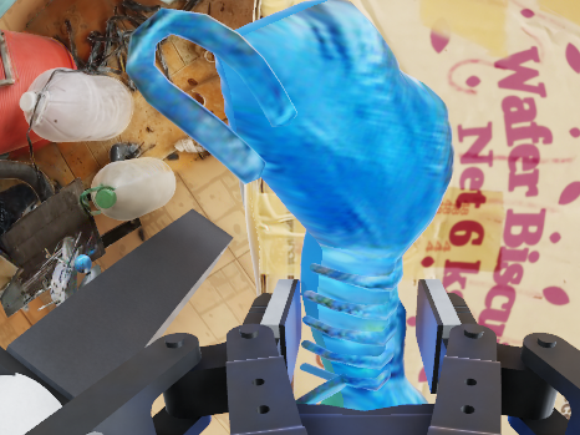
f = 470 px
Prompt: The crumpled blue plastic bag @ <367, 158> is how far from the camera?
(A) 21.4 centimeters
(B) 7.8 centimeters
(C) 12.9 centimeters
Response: C

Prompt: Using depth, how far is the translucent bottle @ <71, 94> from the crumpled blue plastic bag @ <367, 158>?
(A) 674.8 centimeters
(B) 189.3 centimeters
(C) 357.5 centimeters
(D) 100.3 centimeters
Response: D

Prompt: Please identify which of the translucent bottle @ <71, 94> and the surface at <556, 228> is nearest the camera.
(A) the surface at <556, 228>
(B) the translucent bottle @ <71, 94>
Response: A

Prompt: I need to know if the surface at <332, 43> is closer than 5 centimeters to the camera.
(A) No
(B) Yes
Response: A

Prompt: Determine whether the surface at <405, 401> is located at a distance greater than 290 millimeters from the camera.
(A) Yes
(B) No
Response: B

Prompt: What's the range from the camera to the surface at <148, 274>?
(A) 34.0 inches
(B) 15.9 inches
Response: A

